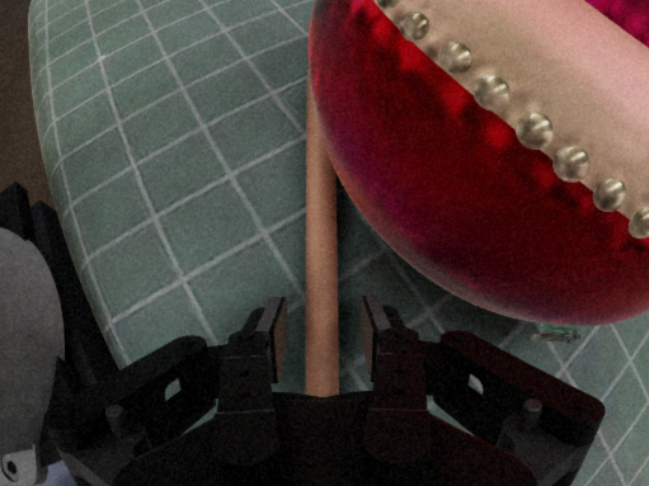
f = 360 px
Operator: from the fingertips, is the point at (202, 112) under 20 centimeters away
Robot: Yes
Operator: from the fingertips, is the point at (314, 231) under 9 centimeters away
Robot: Yes
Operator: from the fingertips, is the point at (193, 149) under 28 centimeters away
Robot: Yes
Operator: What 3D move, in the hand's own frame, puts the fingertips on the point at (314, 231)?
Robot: 0.5 centimeters to the left, 3.6 centimeters up, 2.3 centimeters forward
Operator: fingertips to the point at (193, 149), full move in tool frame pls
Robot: 7.6 centimeters to the left, 7.7 centimeters up, 5.9 centimeters forward
